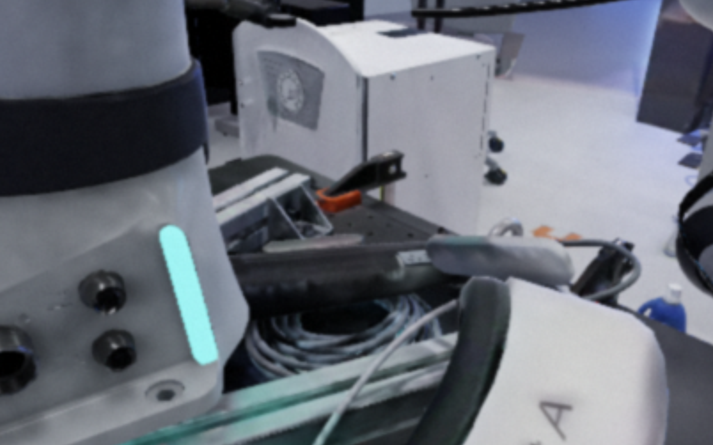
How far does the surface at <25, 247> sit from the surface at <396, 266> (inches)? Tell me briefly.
Approximately 9.5 inches.
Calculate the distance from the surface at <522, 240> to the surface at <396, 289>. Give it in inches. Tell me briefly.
My estimate is 6.7 inches.
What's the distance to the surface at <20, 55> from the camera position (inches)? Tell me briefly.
10.9 inches or so.
